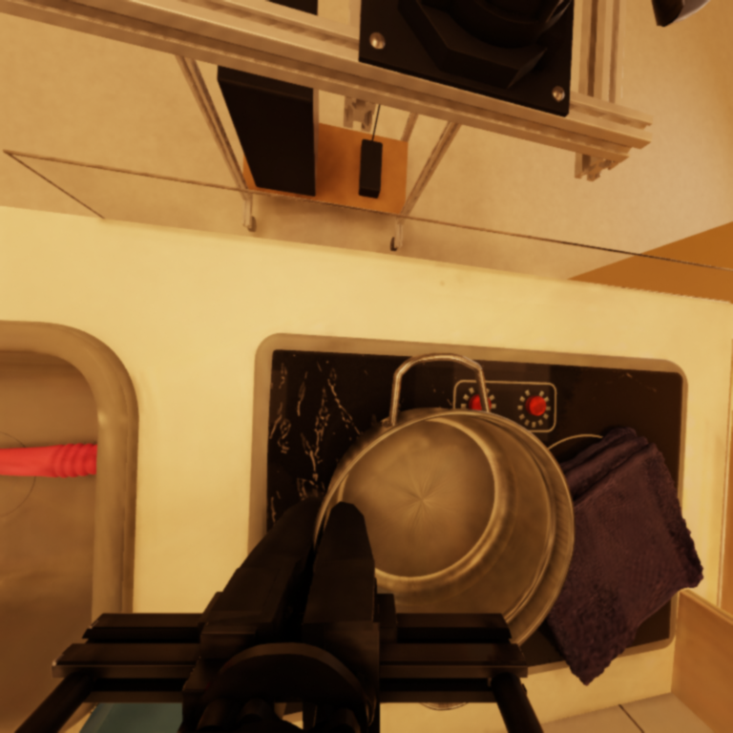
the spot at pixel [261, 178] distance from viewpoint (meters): 0.643
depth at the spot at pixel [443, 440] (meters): 0.116
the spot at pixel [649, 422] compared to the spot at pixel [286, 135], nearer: spot at pixel [649, 422]
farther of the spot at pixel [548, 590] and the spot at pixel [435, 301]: spot at pixel [435, 301]
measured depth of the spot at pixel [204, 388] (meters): 0.120
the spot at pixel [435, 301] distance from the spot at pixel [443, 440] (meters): 0.076
